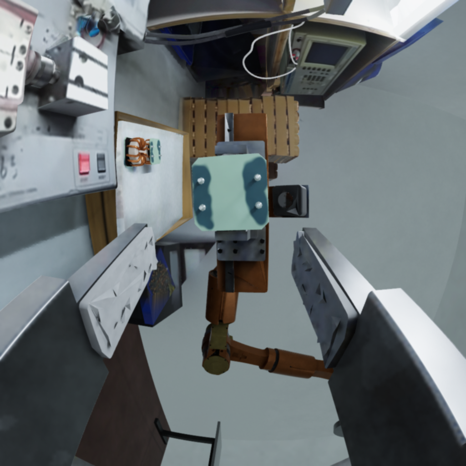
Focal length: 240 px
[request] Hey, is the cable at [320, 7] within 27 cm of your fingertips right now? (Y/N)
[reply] N
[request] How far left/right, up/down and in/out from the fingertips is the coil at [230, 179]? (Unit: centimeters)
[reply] Right 0.1 cm, then up 1.4 cm, then forward 4.6 cm
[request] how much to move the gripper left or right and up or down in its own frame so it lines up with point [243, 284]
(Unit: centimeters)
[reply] Right 1.1 cm, then down 8.4 cm
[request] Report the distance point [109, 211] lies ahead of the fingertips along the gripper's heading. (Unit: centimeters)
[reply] 17.4 cm
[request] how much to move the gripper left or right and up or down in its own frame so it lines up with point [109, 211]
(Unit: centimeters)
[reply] Left 14.2 cm, then down 4.0 cm
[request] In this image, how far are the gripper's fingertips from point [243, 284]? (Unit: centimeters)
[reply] 13.4 cm
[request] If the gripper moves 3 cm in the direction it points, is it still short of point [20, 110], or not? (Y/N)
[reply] Y
